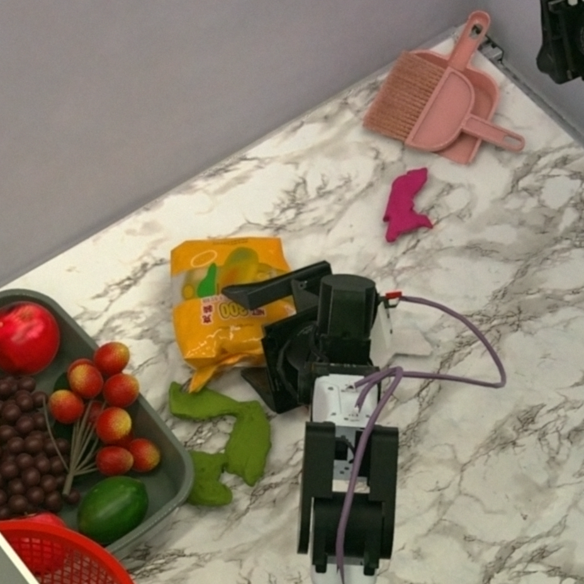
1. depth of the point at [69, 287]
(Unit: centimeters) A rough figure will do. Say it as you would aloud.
Two hundred ninety-four centimetres.
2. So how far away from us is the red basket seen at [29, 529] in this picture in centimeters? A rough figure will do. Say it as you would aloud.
Two hundred forty-eight centimetres.
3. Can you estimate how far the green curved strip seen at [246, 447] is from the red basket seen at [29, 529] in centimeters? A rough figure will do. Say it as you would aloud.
Thirty-nine centimetres.
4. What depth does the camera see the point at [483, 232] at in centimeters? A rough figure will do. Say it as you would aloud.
Three hundred two centimetres.
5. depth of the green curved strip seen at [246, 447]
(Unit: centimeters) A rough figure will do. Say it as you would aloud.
Two hundred eighty centimetres.
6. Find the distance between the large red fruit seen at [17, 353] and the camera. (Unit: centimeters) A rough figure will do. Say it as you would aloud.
Two hundred eighty centimetres.
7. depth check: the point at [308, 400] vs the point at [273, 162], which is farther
The point at [273, 162].
